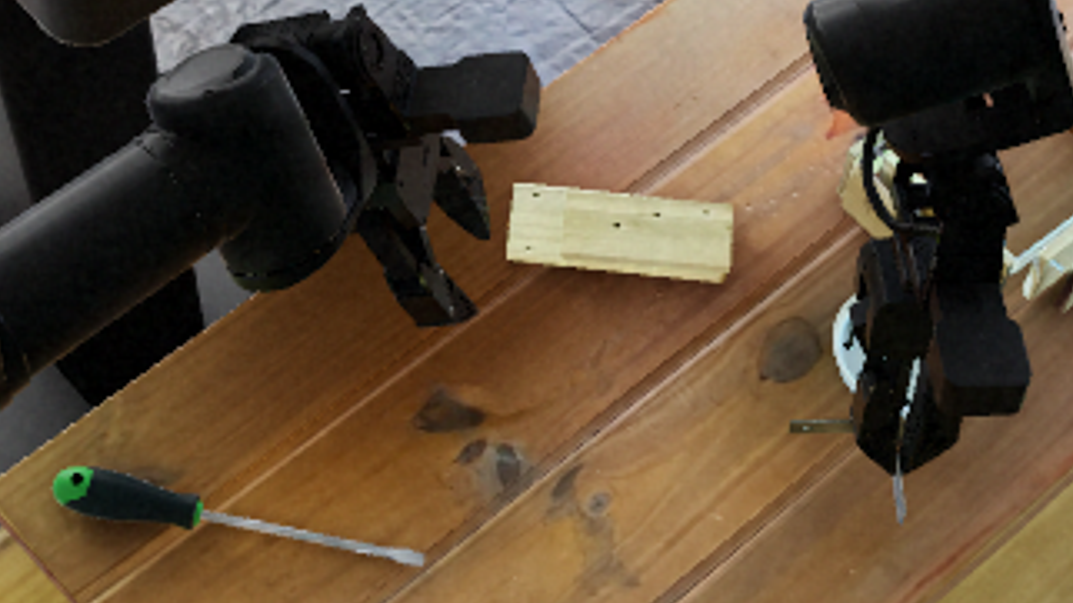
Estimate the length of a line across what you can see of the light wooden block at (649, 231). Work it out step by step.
True size ~ 11.8 cm
Edges: (563, 224), (729, 238)
Apparent size = sqrt((729 - 563)**2 + (238 - 224)**2) = 167 px
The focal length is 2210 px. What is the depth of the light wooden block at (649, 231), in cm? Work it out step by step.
Depth = focal length * true size / apparent size = 2210 * 11.8 / 167 = 156.2 cm
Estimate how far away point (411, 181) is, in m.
1.36
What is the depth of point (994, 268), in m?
1.21
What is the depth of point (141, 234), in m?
1.17
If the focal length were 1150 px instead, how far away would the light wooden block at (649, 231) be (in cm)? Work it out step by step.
Depth = focal length * true size / apparent size = 1150 * 11.8 / 167 = 81.3 cm
